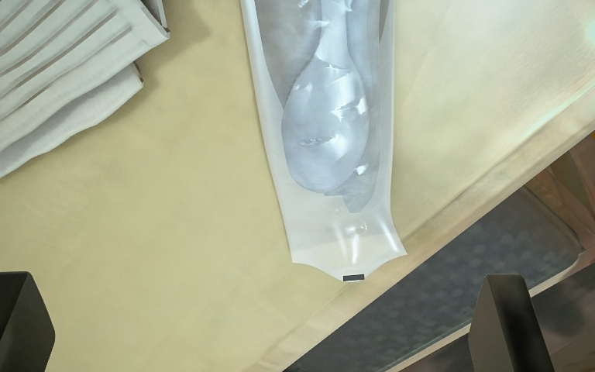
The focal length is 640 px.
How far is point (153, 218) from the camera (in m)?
0.281
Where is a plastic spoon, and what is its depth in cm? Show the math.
Position in the image: (331, 222)
Edges: (264, 142), (393, 136)
Span in the image = √((393 − 264)² + (142 − 136)²) = 129 px
Real span ≈ 4.8 cm
Depth = focal length × real span ÷ span in the image = 640 × 4.8 ÷ 129 = 23.8 cm
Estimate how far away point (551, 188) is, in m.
0.725
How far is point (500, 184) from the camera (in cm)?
26.9
